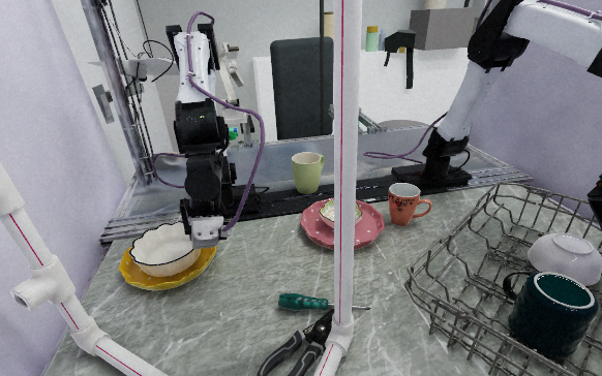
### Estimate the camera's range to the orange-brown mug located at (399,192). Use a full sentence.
Seen from the camera, the orange-brown mug located at (399,192) lies at a depth of 0.768 m.

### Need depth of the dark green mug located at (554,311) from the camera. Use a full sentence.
From the viewpoint of this photo, the dark green mug located at (554,311) is 0.419 m away.

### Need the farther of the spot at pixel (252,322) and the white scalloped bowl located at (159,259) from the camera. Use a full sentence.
Ranking the spot at pixel (252,322) and the white scalloped bowl located at (159,259) by depth, the farther comes out as the white scalloped bowl located at (159,259).

